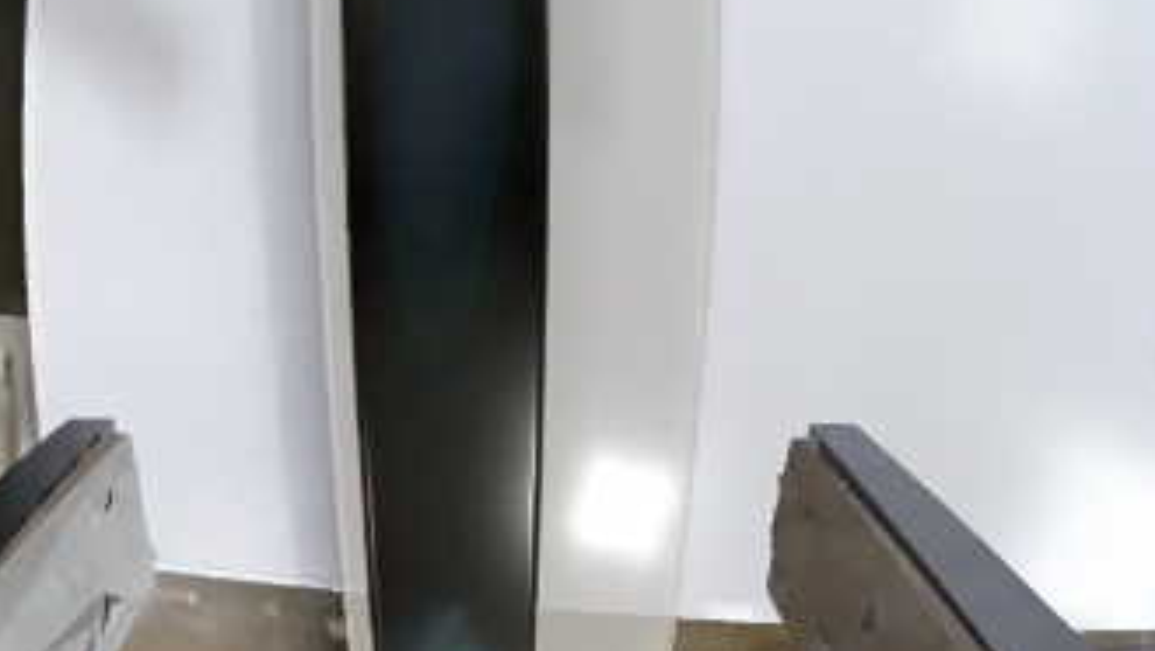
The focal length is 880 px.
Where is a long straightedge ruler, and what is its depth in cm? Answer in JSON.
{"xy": [495, 127], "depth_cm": 10.5}
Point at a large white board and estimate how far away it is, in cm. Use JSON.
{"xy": [988, 187], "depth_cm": 12.0}
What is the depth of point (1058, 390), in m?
0.134
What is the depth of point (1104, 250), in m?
0.123
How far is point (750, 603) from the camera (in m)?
0.150
